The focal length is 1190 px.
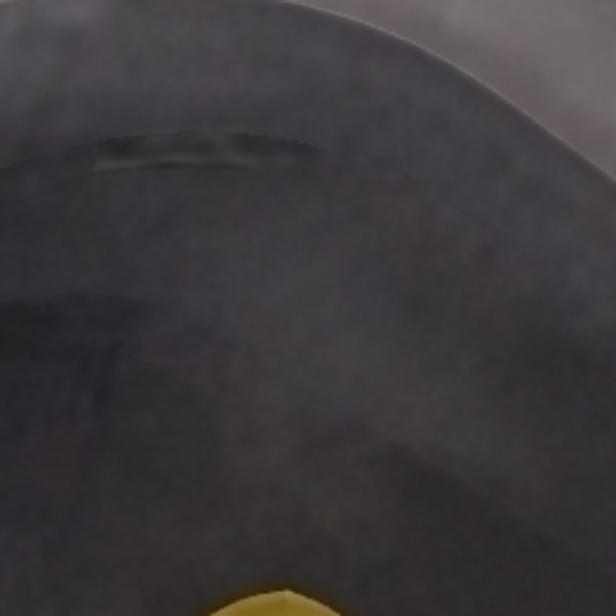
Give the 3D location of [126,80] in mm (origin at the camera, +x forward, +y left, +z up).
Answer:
(83, 13, 16)

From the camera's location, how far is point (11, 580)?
148 millimetres

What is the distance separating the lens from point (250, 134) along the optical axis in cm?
8.7

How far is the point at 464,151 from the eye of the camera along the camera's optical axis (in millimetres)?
91

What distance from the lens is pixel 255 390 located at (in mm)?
150

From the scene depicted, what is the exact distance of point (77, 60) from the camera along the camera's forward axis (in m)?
0.082

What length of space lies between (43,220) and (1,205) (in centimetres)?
1.1

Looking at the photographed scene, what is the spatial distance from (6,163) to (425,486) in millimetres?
90

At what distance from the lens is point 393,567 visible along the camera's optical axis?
0.538ft

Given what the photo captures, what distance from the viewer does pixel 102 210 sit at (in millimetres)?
101

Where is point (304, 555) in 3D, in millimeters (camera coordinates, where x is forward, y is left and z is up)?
(161, 0, -33)

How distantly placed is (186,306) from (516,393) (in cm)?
4.0

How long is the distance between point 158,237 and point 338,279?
0.017 m

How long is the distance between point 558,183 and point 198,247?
0.037 m

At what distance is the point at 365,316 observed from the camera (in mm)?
117

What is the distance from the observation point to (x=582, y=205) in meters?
0.095

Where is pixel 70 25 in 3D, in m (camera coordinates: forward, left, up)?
(0.082, 0.016, 0.019)
